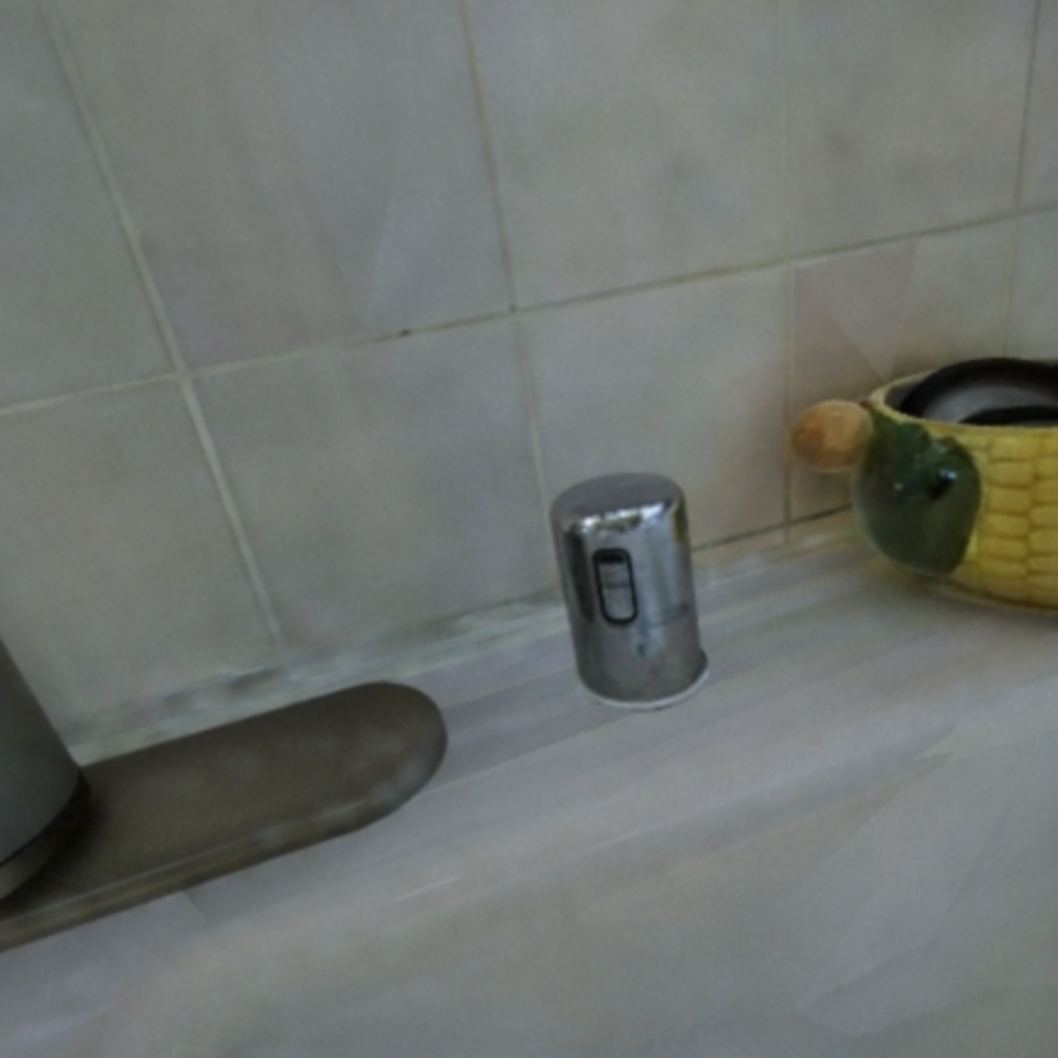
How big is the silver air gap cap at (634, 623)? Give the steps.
Physical size ~ 7.5 cm
Edges: (612, 475), (648, 712)
Size in the image = sqrt((648 - 612)**2 + (712 - 475)**2) = 240 px
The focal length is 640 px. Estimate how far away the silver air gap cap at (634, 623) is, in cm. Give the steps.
Distance = focal length * physical size / size in the image = 640 * 7.5 / 240 = 20.0 cm
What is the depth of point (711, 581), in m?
0.269
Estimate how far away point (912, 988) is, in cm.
20.5
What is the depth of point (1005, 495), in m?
0.196
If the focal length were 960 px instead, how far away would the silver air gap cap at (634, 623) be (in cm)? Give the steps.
Distance = focal length * physical size / size in the image = 960 * 7.5 / 240 = 30.0 cm
